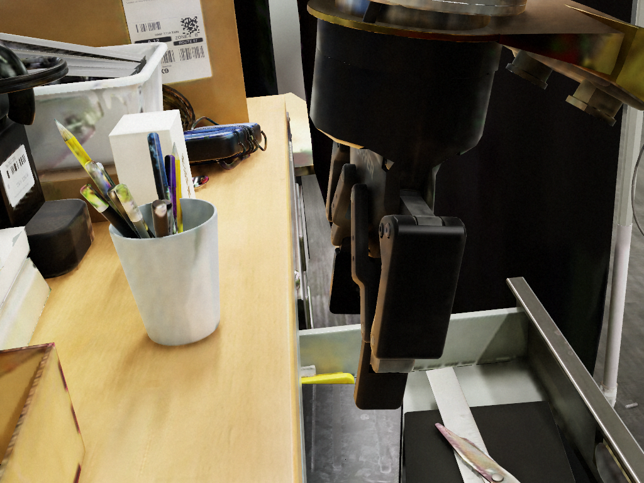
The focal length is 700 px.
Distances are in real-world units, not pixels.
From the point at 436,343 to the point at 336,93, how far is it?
105mm

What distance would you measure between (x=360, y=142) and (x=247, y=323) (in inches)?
11.71

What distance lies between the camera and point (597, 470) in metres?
0.580

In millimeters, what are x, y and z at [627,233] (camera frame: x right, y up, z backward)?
(715, 18, -1631)

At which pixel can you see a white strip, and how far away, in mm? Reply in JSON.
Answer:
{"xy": [463, 422], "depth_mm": 595}

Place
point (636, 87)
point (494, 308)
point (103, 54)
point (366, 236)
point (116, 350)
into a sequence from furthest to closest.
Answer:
point (494, 308)
point (103, 54)
point (116, 350)
point (366, 236)
point (636, 87)

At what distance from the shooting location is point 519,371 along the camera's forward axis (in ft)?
2.314

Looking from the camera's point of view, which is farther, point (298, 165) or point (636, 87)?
point (298, 165)

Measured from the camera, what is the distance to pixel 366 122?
0.886ft

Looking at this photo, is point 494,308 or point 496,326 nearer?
point 496,326

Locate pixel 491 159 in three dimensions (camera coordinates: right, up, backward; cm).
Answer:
(38.9, 18.8, -160.1)

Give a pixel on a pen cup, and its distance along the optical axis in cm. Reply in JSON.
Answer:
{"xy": [163, 300], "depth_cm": 49.8}

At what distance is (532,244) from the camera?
5.546ft

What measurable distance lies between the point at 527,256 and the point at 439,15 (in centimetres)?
153.4

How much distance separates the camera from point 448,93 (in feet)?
0.866

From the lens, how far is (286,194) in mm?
795

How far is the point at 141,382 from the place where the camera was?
0.484 m

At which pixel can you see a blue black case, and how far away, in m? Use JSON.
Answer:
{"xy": [236, 136], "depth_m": 0.858}

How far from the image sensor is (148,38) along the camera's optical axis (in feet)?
3.244

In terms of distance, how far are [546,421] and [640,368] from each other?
160.3 centimetres
